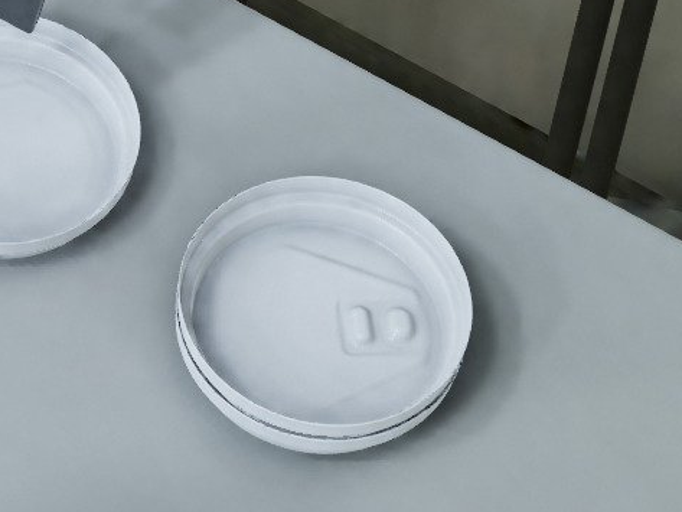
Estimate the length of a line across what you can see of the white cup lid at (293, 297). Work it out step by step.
True size: about 9.3 cm
Edges: (183, 261), (464, 354)
Apparent size = sqrt((464 - 183)^2 + (354 - 261)^2) = 296 px
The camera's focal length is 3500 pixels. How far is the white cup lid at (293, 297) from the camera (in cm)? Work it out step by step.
Depth = focal length * true size / apparent size = 3500 * 9.3 / 296 = 110.0 cm
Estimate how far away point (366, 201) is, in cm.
113.0
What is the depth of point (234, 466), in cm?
109.3
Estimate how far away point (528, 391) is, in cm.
111.5
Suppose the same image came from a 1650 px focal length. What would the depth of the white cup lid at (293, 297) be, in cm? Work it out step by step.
Depth = focal length * true size / apparent size = 1650 * 9.3 / 296 = 51.8 cm
